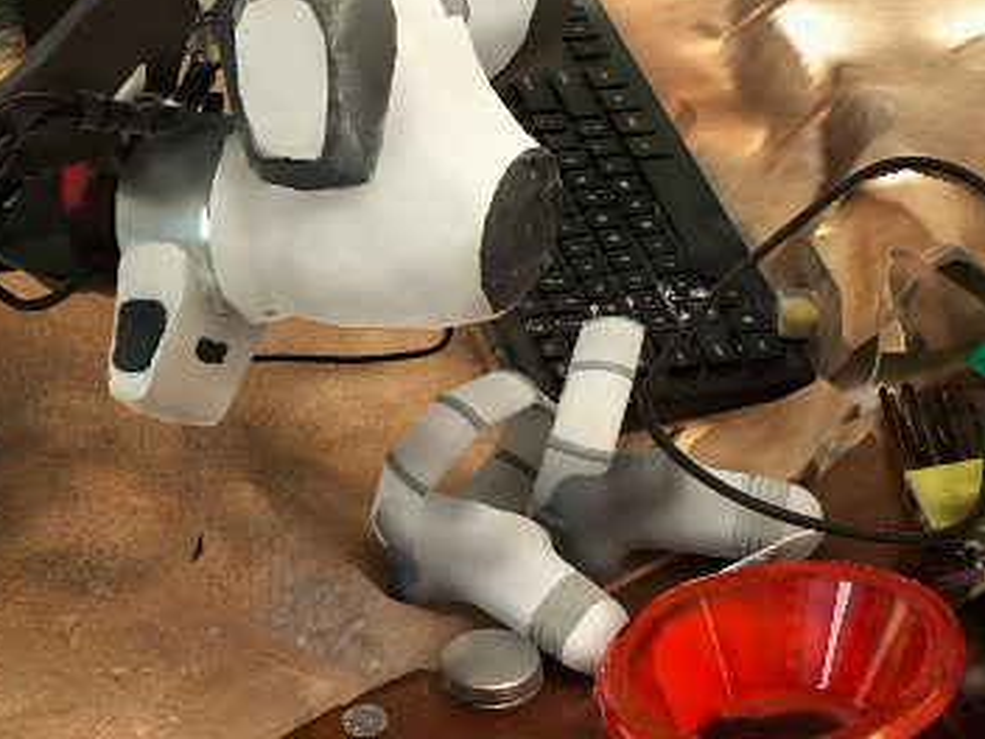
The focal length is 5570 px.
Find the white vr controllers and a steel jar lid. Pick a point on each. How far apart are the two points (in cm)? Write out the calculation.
White vr controllers: at (496, 541), depth ≈ 238.2 cm
Steel jar lid: at (485, 656), depth ≈ 236.9 cm
Offset in the image plane ≈ 4.8 cm
Depth offset = 238.2 - 236.9 = 1.3 cm
Straight-line distance = √(offset in the image plane² + depth offset²) = √(4.8² + 1.3²) = 5.0 cm
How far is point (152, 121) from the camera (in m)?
2.302
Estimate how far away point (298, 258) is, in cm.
228.8
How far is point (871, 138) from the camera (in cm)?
267.5
